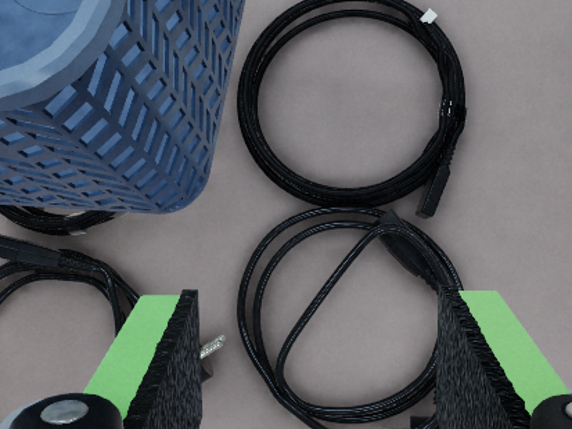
depth from camera for the point at 376,61
(in inches) A rough figure will do.
23 inches

Is the blue plastic basket at 96,50 at a shallower depth than the point at 144,46? Yes or no?
yes

What is the range offset of the point at 328,267 behind the point at 219,35? (in inches) A rough figure will do.
10 inches

Between the blue plastic basket at 96,50 and the point at 328,267, what's the distance? (in inches) A rough figure will do.
15 inches

Who's closer to the camera, the point at 439,222 or the point at 175,320?
the point at 175,320

Looking at this photo, what's the depth of the point at 558,216? (in inches) A rough figure will do.
21 inches

